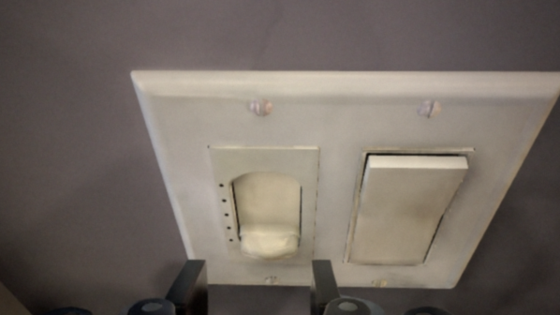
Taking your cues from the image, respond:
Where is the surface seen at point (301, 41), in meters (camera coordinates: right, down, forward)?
(0.005, -0.029, 0.115)

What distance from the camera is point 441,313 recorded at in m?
0.115

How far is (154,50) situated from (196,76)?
0.041 ft

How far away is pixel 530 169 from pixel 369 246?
0.061m

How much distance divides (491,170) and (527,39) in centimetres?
4.3

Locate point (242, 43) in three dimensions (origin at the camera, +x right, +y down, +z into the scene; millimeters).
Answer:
(-10, -29, 116)

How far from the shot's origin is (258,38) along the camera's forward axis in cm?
11.5

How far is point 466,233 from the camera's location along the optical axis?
166mm

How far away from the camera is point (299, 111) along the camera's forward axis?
12.6 cm

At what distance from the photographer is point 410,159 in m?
0.135

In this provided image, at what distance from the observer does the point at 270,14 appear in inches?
4.34

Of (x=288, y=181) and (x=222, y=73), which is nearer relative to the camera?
(x=222, y=73)

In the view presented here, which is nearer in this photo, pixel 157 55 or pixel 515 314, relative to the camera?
pixel 157 55

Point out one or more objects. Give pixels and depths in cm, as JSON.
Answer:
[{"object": "rocker switch", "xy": [409, 183], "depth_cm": 14.0}, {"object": "slider switch", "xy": [284, 246], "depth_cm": 16.6}]

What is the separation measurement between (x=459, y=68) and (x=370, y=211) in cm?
5.7

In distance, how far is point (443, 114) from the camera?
0.410 feet

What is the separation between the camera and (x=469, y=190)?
0.487 feet

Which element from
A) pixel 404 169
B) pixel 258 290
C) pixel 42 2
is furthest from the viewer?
pixel 258 290
